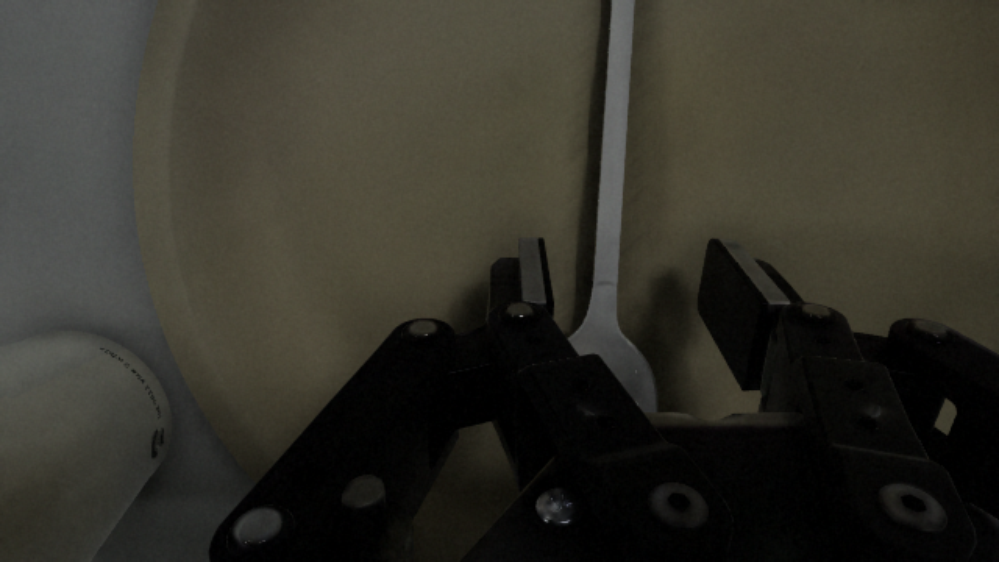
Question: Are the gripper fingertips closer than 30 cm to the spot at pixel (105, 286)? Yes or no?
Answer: Yes

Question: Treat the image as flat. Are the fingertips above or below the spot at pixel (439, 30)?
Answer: Below

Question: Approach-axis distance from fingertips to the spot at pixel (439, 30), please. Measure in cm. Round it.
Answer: About 3 cm

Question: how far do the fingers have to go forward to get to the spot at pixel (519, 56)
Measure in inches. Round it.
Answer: About 1 in

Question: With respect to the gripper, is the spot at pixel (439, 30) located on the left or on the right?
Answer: Left

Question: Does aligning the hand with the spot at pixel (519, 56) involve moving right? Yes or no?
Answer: No

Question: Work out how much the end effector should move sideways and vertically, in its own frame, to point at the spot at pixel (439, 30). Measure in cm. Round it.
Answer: Left by 5 cm, up by 6 cm

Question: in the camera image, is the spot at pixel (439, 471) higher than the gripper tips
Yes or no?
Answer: No

